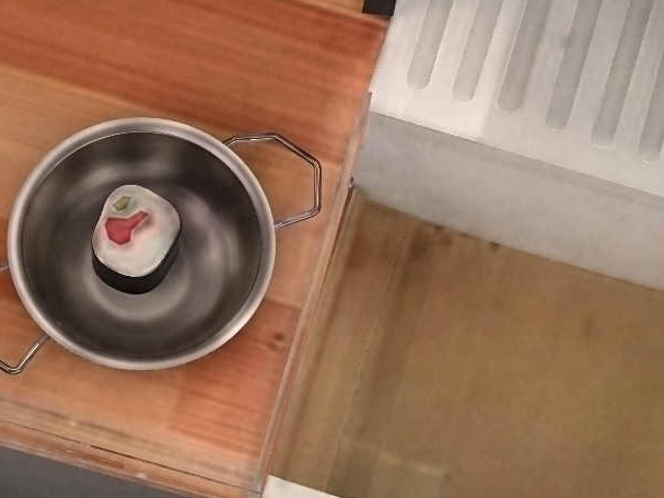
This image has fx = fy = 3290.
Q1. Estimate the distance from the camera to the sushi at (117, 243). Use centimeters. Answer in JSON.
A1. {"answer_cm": 117.5}

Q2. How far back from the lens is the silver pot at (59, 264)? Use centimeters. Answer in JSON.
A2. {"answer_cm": 119.3}

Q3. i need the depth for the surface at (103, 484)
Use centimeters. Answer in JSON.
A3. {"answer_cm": 121.3}

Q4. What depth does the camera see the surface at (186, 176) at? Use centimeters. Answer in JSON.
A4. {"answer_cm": 120.1}

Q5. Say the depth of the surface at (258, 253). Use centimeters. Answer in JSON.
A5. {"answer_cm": 117.6}

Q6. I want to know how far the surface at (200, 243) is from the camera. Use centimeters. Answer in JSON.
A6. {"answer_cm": 120.0}

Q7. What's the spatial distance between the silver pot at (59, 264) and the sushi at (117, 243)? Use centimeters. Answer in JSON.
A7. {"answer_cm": 2.9}

